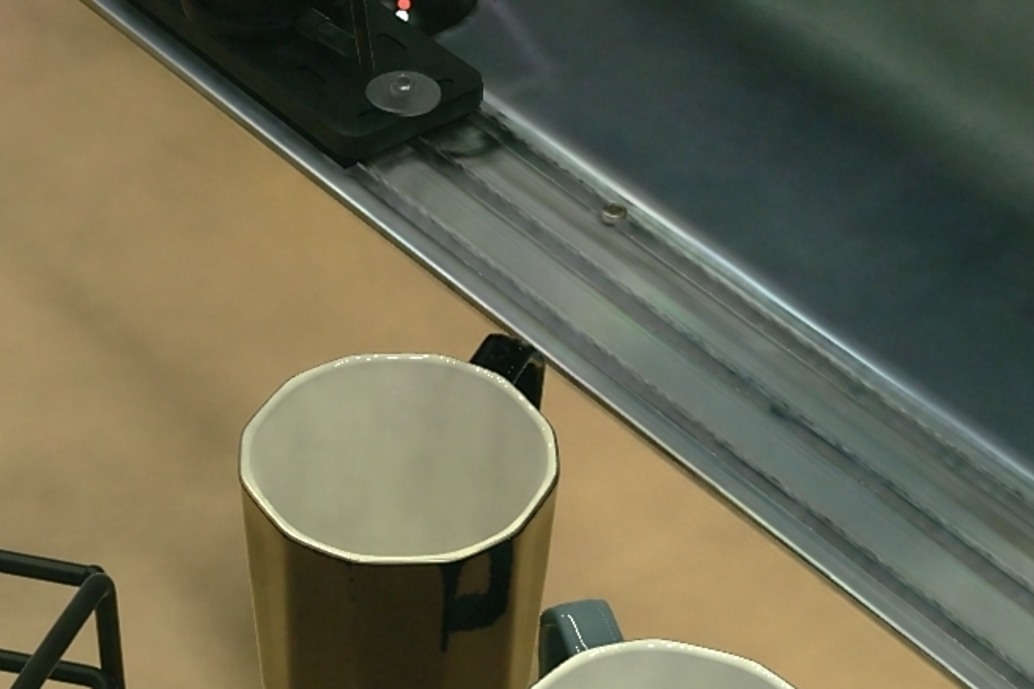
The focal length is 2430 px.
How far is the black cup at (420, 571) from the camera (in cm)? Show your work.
Physical size ≈ 8.0 cm
Opposite edges: (250, 590), (549, 557)
Apparent size = sqrt((549 - 250)^2 + (590 - 557)^2) = 301 px
Depth = focal length * physical size / apparent size = 2430 * 8.0 / 301 = 64.6 cm
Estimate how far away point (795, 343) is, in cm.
88.0
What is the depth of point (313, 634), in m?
0.637
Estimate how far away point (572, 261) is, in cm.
91.1
